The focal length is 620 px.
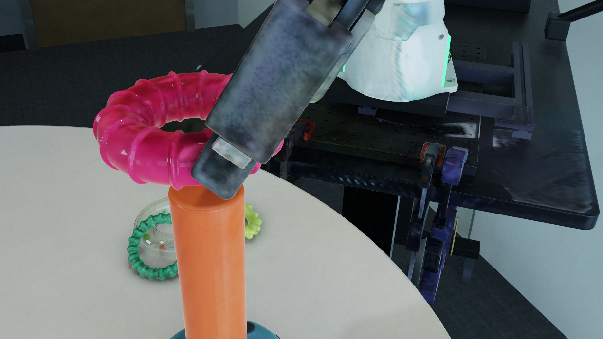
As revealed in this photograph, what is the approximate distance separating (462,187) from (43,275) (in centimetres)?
49.5

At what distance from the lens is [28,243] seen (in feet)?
1.936

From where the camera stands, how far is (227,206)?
32.0 cm

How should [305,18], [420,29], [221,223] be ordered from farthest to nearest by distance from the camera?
[420,29], [221,223], [305,18]

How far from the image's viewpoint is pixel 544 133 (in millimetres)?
916

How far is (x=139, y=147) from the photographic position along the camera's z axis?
0.280 m

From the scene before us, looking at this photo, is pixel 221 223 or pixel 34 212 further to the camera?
pixel 34 212

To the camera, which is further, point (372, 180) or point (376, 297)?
point (372, 180)

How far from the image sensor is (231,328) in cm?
36.6

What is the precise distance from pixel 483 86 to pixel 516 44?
0.431 feet

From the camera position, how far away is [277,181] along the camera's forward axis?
0.692m

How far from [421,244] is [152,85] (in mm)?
622

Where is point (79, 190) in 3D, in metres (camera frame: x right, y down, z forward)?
(-0.239, 0.023, 0.667)

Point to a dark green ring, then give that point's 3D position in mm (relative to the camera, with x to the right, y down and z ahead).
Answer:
(154, 275), at (-129, 93, 548)

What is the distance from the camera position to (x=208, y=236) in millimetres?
324

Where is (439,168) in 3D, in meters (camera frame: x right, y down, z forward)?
(0.180, -0.002, 0.817)

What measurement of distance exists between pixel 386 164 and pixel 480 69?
30.6 centimetres

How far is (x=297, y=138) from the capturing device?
0.822 metres
